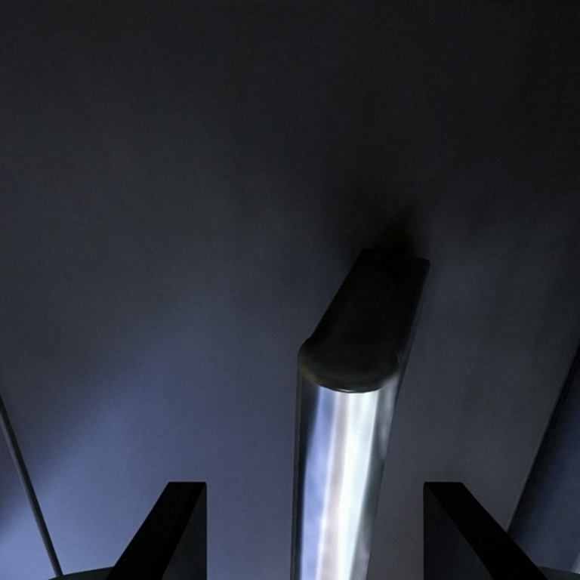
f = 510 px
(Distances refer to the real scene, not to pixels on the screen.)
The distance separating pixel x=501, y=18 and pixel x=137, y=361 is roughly 4 inches.
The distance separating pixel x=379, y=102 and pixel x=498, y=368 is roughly 2 inches.
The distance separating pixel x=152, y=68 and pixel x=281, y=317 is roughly 2 inches.
